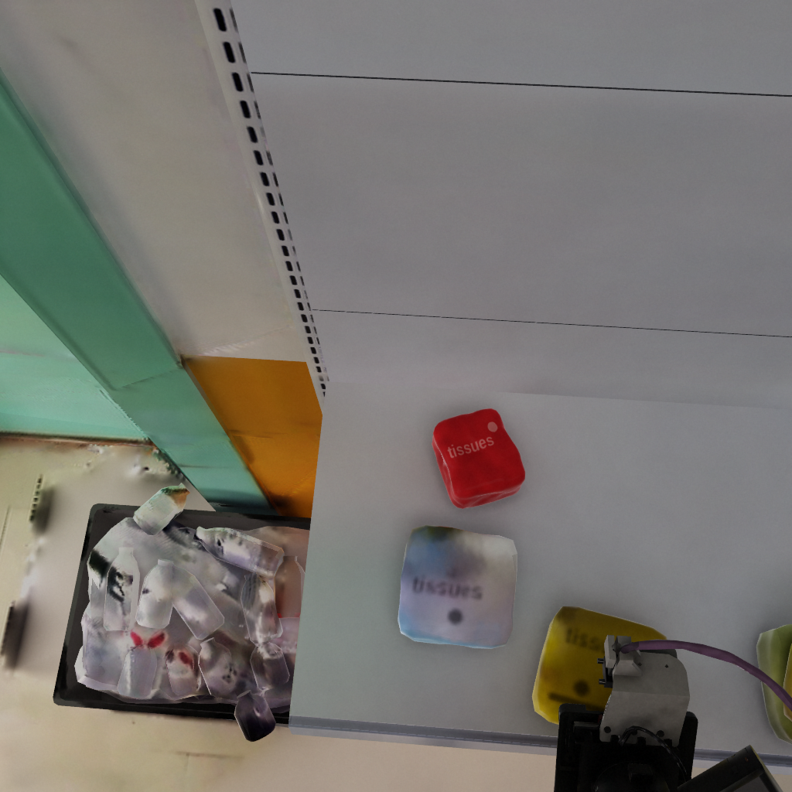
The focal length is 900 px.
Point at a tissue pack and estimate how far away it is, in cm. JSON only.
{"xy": [441, 575], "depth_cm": 82.4}
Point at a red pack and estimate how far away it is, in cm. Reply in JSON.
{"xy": [457, 443], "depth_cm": 87.1}
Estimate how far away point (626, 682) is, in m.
0.671
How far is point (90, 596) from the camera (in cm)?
175.6
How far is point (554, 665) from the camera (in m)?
0.796
